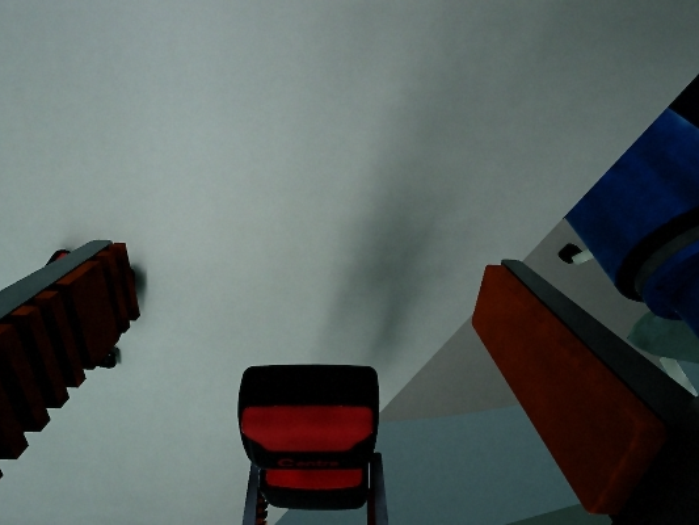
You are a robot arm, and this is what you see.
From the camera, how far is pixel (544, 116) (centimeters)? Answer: About 18.5 cm
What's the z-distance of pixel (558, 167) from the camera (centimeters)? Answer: About 20.6 cm
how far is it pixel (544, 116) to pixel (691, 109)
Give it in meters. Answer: About 0.724 m
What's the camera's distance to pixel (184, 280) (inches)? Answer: About 10.4 in
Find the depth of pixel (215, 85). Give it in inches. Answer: About 6.6 in
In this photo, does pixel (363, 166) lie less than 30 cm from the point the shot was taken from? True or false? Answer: True
